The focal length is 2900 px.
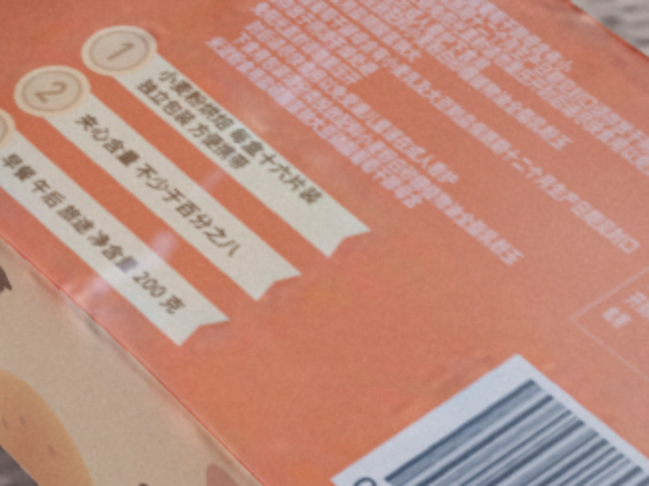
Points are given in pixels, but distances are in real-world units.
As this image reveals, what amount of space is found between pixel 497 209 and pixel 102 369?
5.5 cm

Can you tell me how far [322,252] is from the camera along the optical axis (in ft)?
1.212

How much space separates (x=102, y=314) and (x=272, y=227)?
0.025m

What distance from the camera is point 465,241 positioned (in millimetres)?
369

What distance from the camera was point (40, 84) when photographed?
39.4cm

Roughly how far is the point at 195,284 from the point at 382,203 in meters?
0.027

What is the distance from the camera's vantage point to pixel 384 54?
39.3 centimetres

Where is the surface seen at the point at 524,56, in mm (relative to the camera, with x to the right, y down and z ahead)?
(27, -25, 390)

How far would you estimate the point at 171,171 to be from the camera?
15.01 inches

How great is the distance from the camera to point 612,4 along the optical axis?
1.538 feet

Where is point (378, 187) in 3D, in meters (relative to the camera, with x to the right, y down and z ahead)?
(0.007, -0.007, 0.376)

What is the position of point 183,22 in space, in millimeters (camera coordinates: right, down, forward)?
(-20, -31, 400)

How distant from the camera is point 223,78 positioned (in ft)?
1.287

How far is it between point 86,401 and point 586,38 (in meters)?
0.083

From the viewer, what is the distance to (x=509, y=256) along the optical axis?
1.202 feet

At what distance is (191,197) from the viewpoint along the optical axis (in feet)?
1.240

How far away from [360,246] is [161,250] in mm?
26
